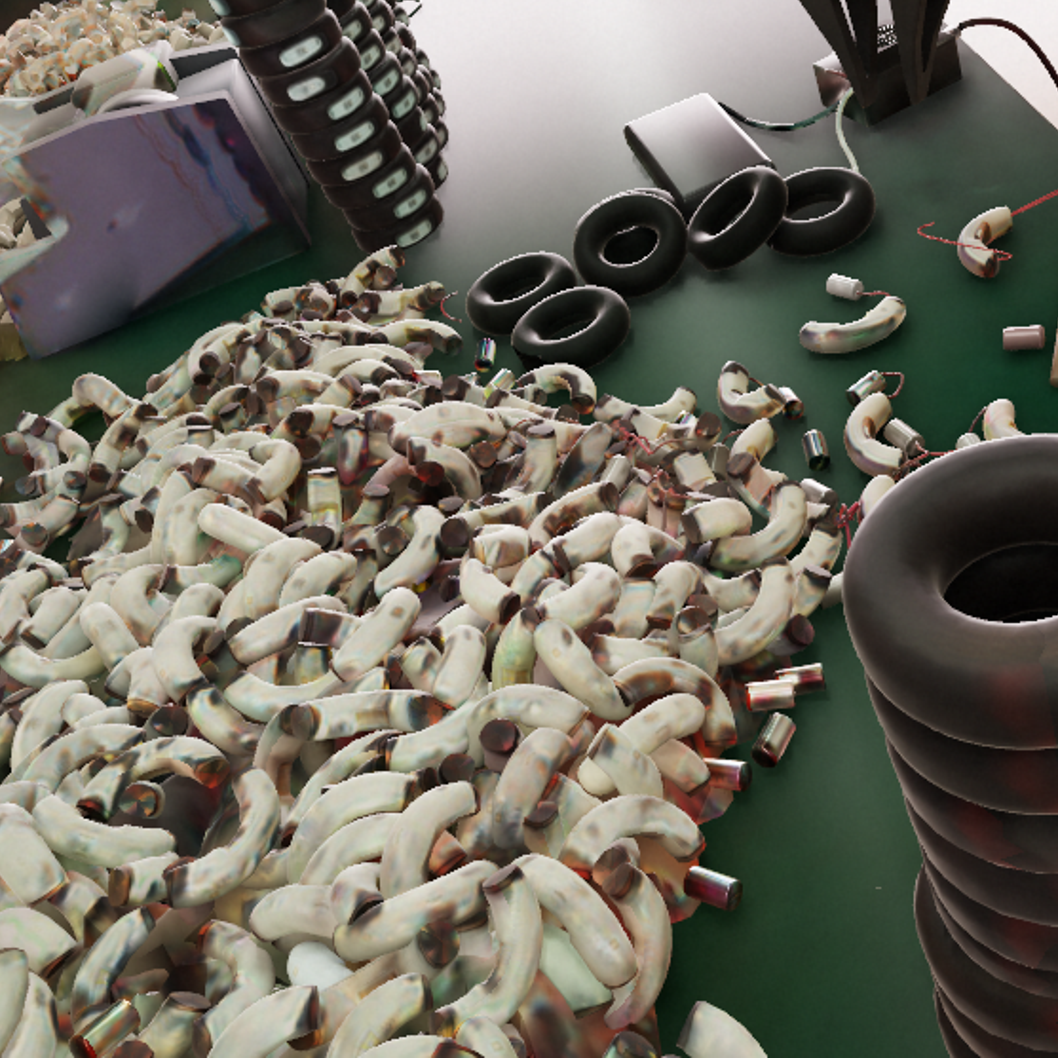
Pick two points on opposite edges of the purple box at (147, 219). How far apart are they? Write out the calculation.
Physical span ~ 20.4 cm
Endpoints: (86, 68), (180, 301)
Span in the image = sqrt((180 - 86)**2 + (301 - 68)**2) = 251 px
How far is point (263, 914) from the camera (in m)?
0.409
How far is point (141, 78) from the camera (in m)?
0.941
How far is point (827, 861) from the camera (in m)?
0.427
